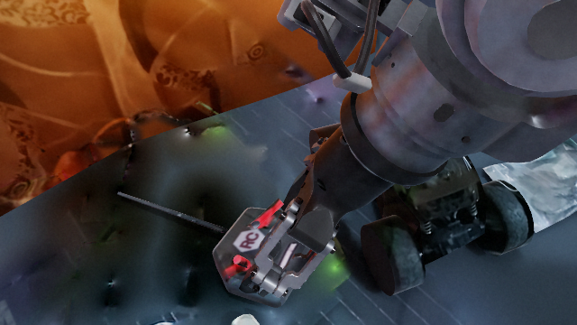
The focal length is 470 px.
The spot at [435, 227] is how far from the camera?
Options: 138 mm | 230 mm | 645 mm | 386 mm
386 mm
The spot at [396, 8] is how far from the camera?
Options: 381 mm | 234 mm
234 mm
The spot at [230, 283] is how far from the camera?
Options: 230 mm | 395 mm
395 mm
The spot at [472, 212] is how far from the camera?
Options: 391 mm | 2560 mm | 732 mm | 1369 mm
391 mm
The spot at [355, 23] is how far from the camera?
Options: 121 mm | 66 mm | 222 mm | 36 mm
222 mm
